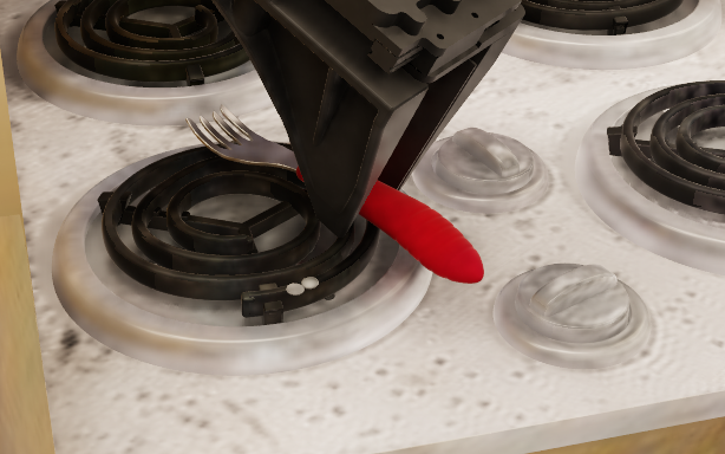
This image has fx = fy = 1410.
What depth does the camera see pixel <546, 215> at in millimeters? Format: JSON
Answer:
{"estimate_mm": 538}
the camera and the stove knob @ <504, 164> more than 280 mm apart? Format: JSON
Answer:
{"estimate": true}
What is the depth value of pixel <150, 201> in millimeters? Format: JSON
Answer:
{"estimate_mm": 506}
What's the distance from my viewpoint to pixel <450, 63> in millimeters? Format: JSON
Answer:
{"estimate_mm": 437}
Estimate depth: the fork @ <446, 253>. Measure in millimeters. Format: JSON
Answer:
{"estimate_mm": 475}
